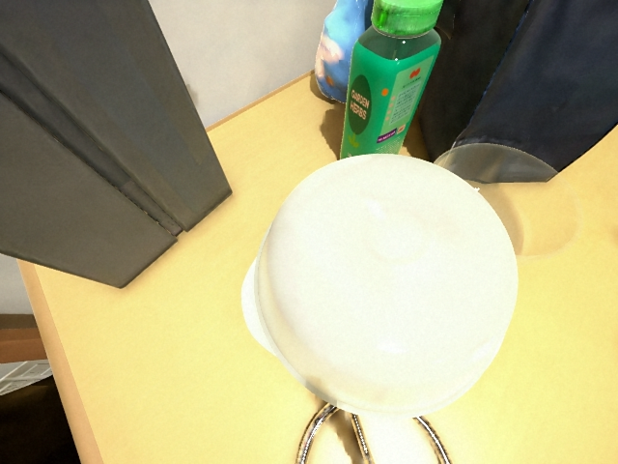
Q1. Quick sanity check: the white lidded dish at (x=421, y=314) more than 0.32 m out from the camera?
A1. Nope.

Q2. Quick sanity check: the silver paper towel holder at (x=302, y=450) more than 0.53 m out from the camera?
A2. Nope.

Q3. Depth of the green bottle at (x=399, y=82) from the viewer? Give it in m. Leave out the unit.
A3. 0.239

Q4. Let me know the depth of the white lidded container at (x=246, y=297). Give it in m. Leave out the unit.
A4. 0.206

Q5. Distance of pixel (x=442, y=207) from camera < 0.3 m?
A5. Yep.

